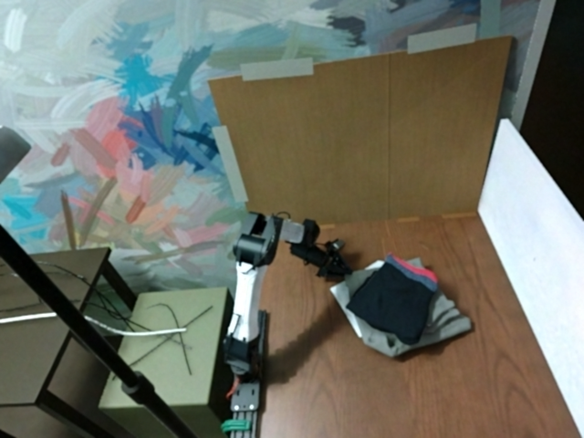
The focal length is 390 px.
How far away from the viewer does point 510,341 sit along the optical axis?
1042 mm

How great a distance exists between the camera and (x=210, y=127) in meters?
1.228

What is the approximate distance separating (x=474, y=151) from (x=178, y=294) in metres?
1.256

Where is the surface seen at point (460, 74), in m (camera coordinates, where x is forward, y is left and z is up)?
(1.080, -0.467, 0.401)

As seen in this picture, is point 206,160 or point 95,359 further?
point 95,359

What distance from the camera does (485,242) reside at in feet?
4.234

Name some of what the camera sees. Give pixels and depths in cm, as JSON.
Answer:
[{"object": "dark folded clothing", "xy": [406, 298], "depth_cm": 106.2}]

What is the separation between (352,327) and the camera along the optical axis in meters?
1.146

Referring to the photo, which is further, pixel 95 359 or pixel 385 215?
pixel 95 359

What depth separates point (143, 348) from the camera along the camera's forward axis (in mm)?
1485

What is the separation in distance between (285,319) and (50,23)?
1042 millimetres

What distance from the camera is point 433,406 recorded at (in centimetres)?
95.8

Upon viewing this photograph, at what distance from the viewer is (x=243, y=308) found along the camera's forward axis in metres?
0.965

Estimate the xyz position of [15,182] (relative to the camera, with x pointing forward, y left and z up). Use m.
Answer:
(1.403, 0.994, 0.133)

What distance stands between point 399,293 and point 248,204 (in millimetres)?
623

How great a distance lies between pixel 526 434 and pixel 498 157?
2.465 ft

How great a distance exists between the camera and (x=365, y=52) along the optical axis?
105.6cm

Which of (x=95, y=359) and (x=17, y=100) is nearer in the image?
(x=17, y=100)
